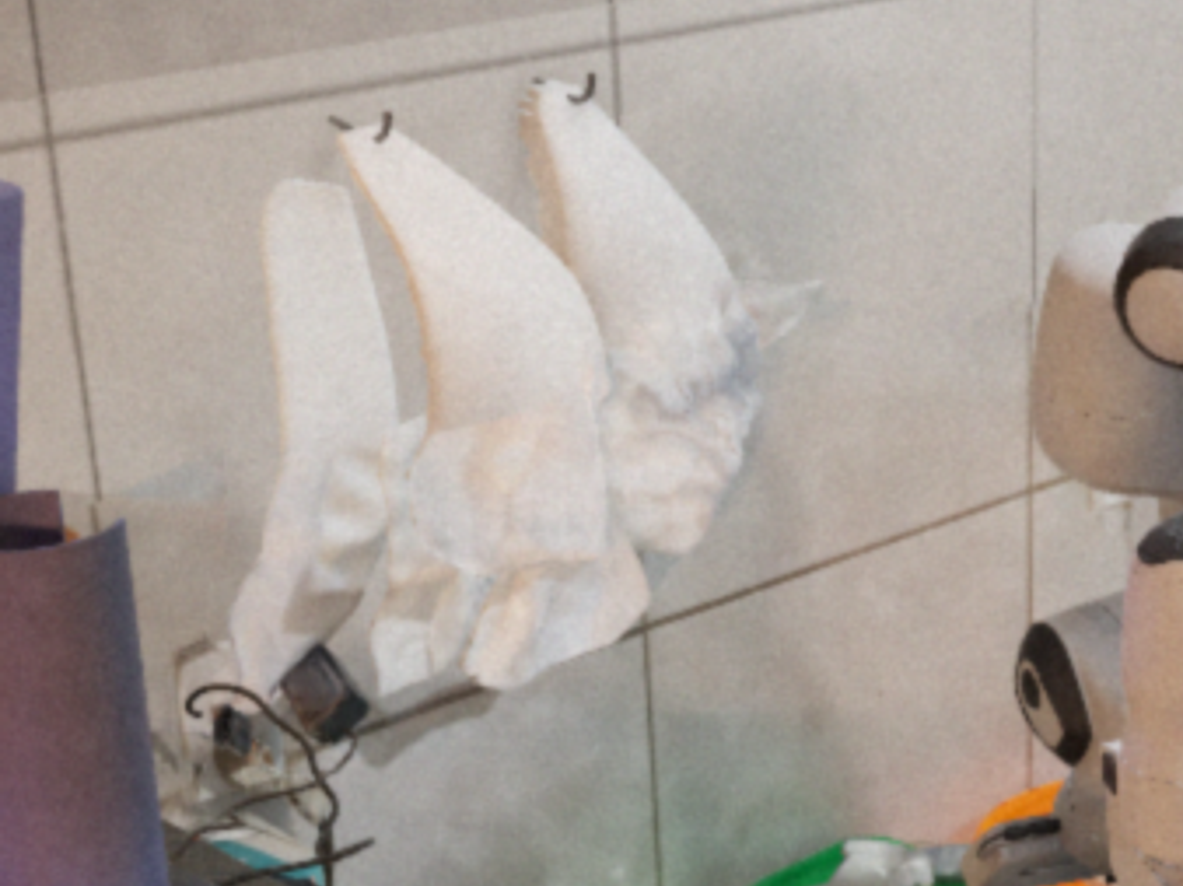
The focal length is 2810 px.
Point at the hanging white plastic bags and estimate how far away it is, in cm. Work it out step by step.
Location: (530, 488)
Edges: (412, 140), (442, 668)
Size in the image = √((442 − 412)² + (668 − 140)²) = 529 px
True size ≈ 37.1 cm
Distance = focal length × true size ÷ size in the image = 2810 × 37.1 ÷ 529 = 197.1 cm
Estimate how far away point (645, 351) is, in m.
2.012
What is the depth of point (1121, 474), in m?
1.964
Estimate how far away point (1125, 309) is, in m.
1.810
